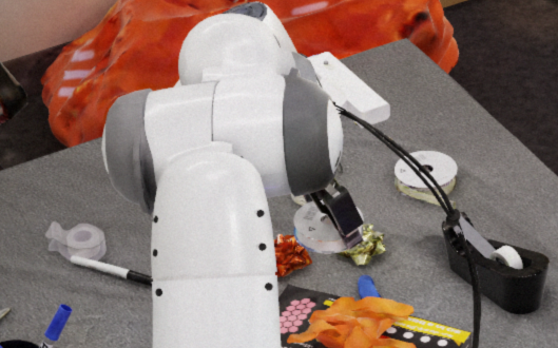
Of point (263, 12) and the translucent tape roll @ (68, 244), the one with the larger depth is the translucent tape roll @ (68, 244).
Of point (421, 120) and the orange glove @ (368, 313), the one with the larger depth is point (421, 120).
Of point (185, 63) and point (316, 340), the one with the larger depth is point (316, 340).
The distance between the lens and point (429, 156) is 309 cm.
